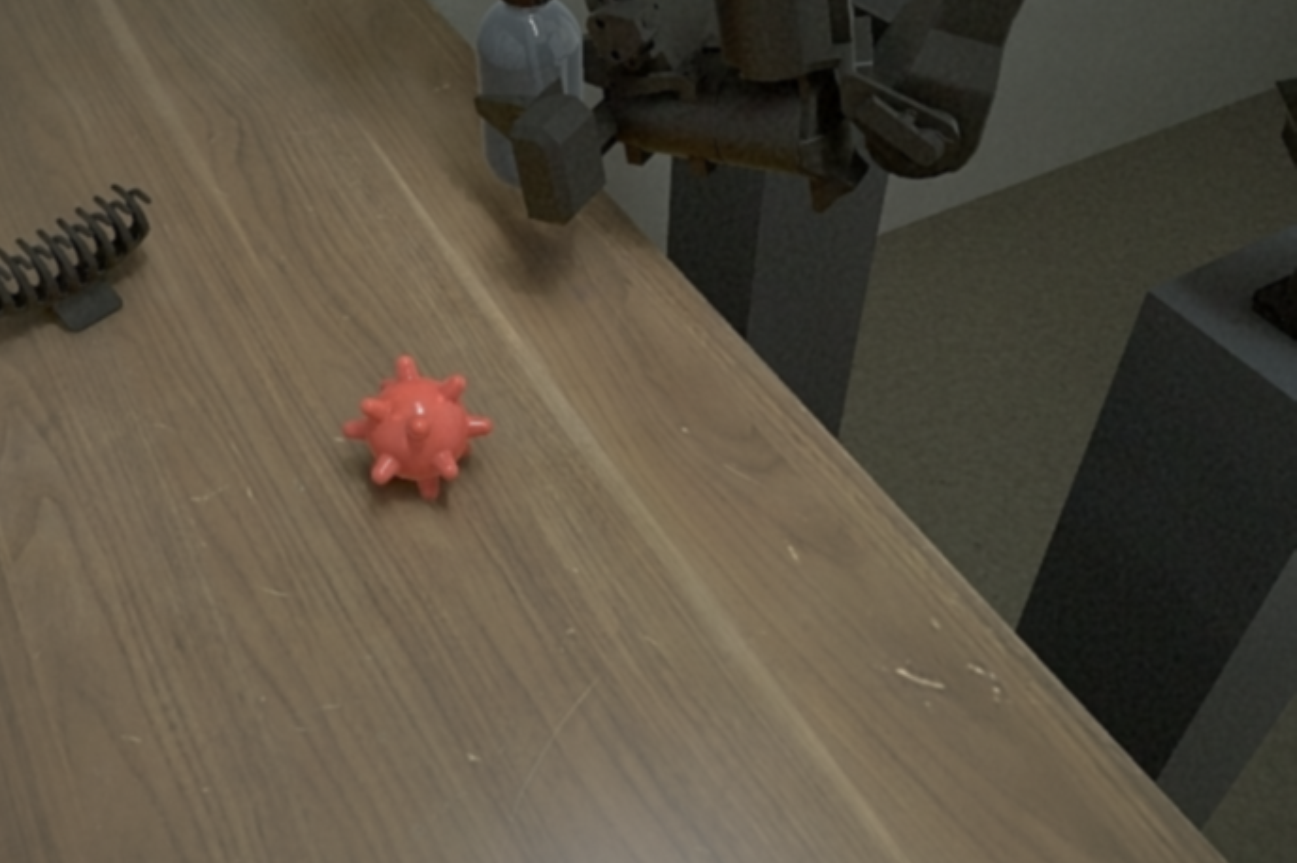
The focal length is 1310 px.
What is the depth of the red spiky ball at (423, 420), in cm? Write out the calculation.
Actual size ≈ 6.4 cm
Edge pixels: (373, 479), (461, 377)
Apparent size = sqrt((461 - 373)^2 + (479 - 377)^2) = 135 px
Distance = focal length * actual size / apparent size = 1310 * 6.4 / 135 = 62.1 cm
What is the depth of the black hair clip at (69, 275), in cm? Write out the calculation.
Actual size ≈ 5.4 cm
Edge pixels: (50, 235), (93, 323)
Apparent size = sqrt((93 - 50)^2 + (323 - 235)^2) = 98 px
Distance = focal length * actual size / apparent size = 1310 * 5.4 / 98 = 72.2 cm
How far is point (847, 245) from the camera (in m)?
1.204
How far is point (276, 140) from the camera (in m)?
0.871
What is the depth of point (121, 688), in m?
0.569
